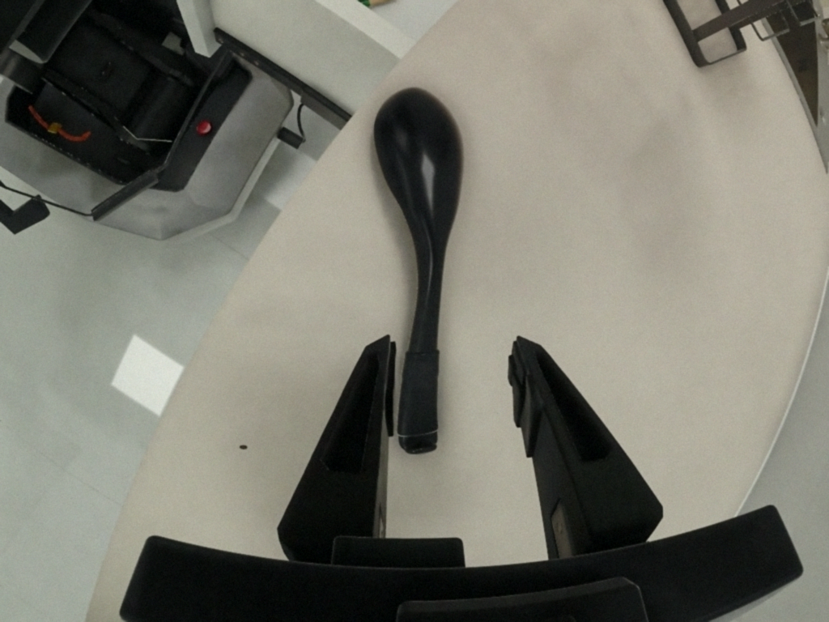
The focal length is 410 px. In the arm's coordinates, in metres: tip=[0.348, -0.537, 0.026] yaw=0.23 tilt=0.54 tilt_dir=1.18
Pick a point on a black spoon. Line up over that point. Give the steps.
Black spoon: at (419, 132)
Where the gripper would land: (398, 316)
Offset right in the image ≈ 0.002 m
Offset up in the image ≈ 0.075 m
Image right, in the arm's axes = (cos(yaw), sin(yaw)) = (cos(0.23), sin(0.23)) = (0.974, 0.228)
Image up, in the arm's axes = (-sin(yaw), cos(yaw)) = (-0.228, 0.974)
Move = offset right × image right + offset up × image up = 0.002 × (0.974, 0.228) + 0.075 × (-0.228, 0.974) = (-0.015, 0.074) m
New position = tip + move = (0.348, -0.537) + (-0.015, 0.074) = (0.333, -0.463) m
Distance to move = √((-0.015)² + 0.074²) = 0.076 m
Lined up before the move (within 0.02 m)? 0.076 ≥ 0.02, so no
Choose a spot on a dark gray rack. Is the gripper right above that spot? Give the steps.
Dark gray rack: at (727, 17)
Where the gripper would land: (398, 316)
Offset right in the image ≈ 0.231 m
Offset up in the image ≈ 0.209 m
Image right, in the arm's axes = (cos(yaw), sin(yaw)) = (cos(0.23), sin(0.23)) = (0.974, 0.228)
Image up, in the arm's axes = (-sin(yaw), cos(yaw)) = (-0.228, 0.974)
Move = offset right × image right + offset up × image up = 0.231 × (0.974, 0.228) + 0.209 × (-0.228, 0.974) = (0.177, 0.256) m
New position = tip + move = (0.348, -0.537) + (0.177, 0.256) = (0.525, -0.281) m
Distance to move = √(0.177² + 0.256²) = 0.311 m
Lined up (within 0.02 m)? 0.311 ≥ 0.02, so no
